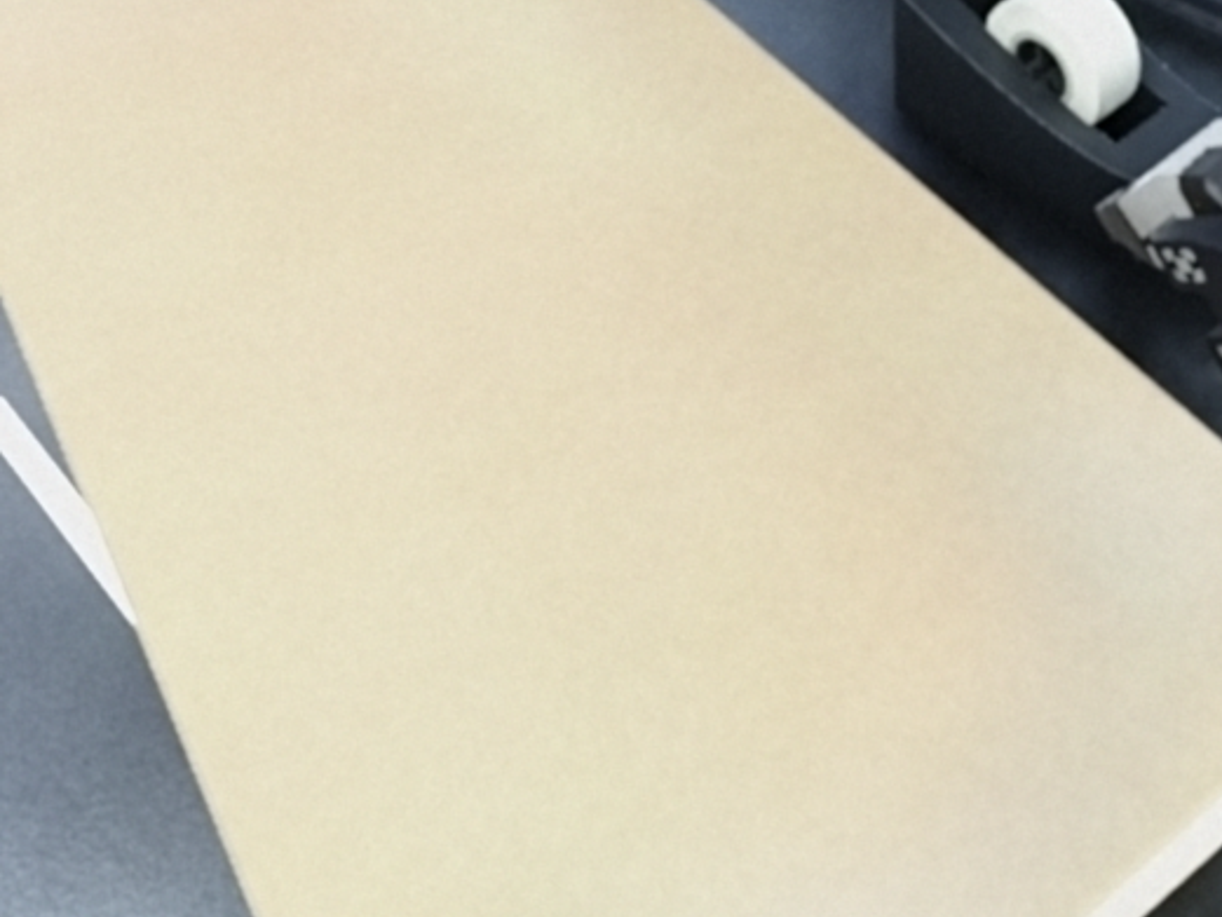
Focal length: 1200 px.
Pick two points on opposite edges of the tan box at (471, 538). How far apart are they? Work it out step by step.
Real span ≈ 19.2 cm
Opposite edges: (220, 831), (837, 112)
Span in pixels = √((837 − 220)² + (831 − 112)²) = 947 px
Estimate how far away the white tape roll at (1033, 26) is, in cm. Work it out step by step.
Real span ≈ 3.4 cm
Opposite edges: (1030, 78), (1116, 9)
Span in pixels = √((1116 − 1030)² + (78 − 9)²) = 110 px
Distance from the camera = focal length × real span / span in pixels = 1200 × 3.4 / 110 = 37.1 cm
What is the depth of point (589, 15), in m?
0.318
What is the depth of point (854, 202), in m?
0.269
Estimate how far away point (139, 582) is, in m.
0.239
